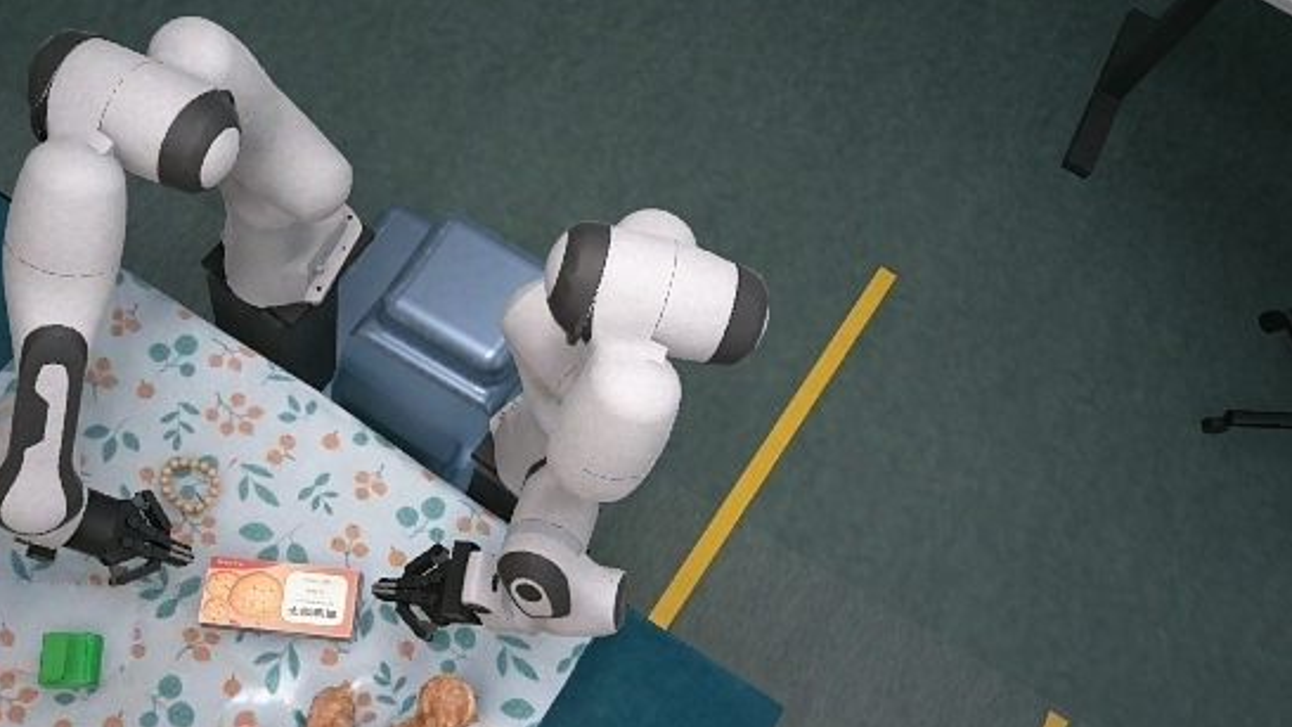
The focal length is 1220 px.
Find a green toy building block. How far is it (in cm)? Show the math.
Pixel: (62, 668)
Opposite edges: (40, 660), (101, 660)
Apparent span = 101 − 40 = 61 px
Actual span ≈ 7.3 cm
Depth = focal length × actual span ÷ apparent span = 1220 × 7.3 ÷ 61 = 146.0 cm
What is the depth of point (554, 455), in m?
1.216
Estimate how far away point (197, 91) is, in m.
1.197
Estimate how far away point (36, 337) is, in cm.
118.8
